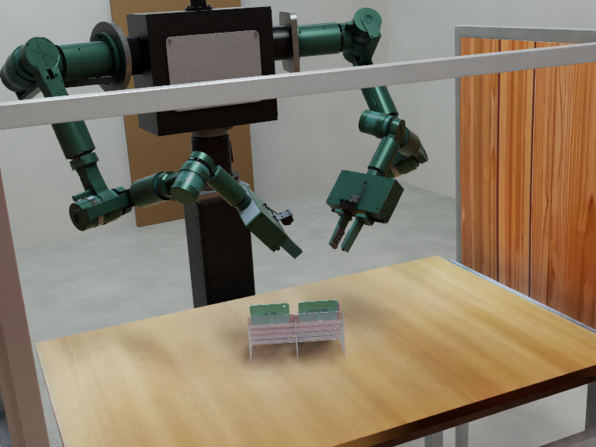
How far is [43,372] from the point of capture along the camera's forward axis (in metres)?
1.610

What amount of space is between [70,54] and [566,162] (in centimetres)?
114.0

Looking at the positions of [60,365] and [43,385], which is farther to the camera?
[43,385]

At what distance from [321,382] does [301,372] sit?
0.197 feet

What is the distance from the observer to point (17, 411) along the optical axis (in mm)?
1034

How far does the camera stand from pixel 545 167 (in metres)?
1.802

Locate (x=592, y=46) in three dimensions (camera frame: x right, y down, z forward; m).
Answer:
(0.494, -0.297, 1.278)

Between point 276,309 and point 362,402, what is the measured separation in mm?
262

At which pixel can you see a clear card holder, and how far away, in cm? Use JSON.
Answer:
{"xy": [276, 334], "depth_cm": 163.5}

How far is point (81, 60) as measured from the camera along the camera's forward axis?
5.563 ft

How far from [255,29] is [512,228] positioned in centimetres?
82.5

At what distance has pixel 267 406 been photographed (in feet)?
4.690

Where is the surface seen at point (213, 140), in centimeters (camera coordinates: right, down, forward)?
(-21.3, -21.1, 192.2)

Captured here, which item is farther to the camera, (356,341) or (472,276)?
(472,276)

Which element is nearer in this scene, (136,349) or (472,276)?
(136,349)

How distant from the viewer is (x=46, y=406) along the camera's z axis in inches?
115.67

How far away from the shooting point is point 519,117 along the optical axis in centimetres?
185.9

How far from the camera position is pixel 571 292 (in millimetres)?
1801
